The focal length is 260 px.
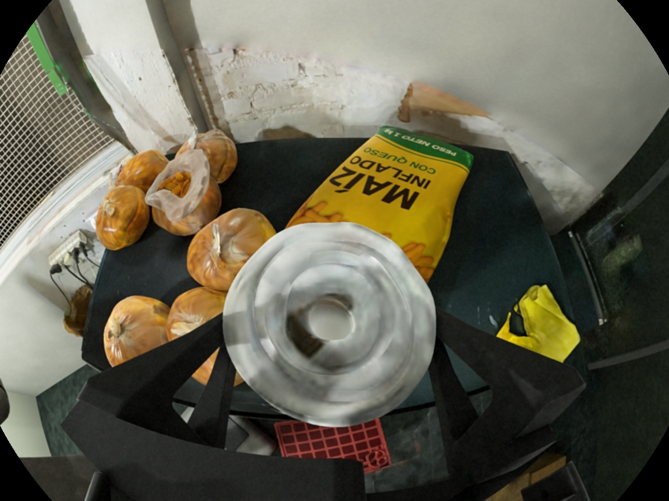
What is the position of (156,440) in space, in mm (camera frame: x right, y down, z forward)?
(-35, 37, 32)

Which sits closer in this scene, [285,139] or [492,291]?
[492,291]

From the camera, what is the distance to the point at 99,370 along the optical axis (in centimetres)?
35.7

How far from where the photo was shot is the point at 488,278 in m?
0.453

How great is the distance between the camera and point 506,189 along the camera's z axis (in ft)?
1.851

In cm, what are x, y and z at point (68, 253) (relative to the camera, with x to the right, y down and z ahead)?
(-104.2, 1.3, 64.0)

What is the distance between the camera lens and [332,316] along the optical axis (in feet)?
0.446

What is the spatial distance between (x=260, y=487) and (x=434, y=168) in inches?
20.98

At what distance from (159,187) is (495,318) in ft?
2.364

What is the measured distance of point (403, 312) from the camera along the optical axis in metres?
0.096

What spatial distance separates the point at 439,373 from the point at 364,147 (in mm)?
503

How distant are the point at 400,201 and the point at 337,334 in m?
0.291

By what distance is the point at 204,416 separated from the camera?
8.0cm

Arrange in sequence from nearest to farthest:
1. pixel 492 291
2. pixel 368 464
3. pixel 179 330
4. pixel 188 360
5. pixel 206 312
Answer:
pixel 188 360, pixel 179 330, pixel 206 312, pixel 492 291, pixel 368 464

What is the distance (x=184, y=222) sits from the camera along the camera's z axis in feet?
1.468

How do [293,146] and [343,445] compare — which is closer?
[293,146]

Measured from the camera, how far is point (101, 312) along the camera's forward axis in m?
0.414
